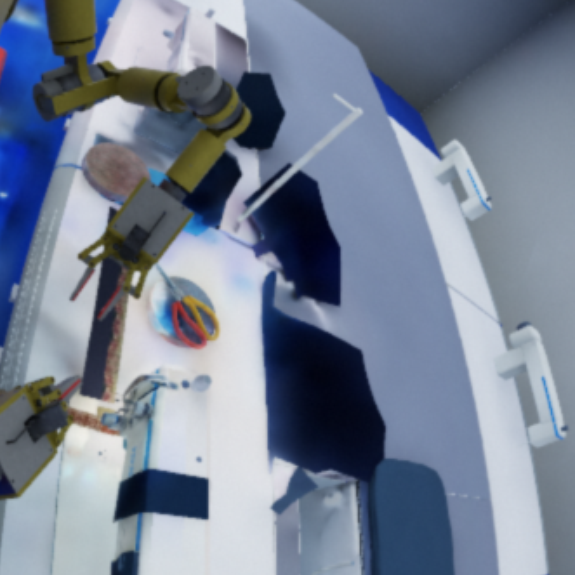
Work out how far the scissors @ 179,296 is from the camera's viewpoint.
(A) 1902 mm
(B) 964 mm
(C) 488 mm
(B) 964 mm

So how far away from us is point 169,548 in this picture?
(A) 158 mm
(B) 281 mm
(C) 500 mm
(C) 500 mm

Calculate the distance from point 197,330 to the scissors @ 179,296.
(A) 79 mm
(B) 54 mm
(A) 79 mm

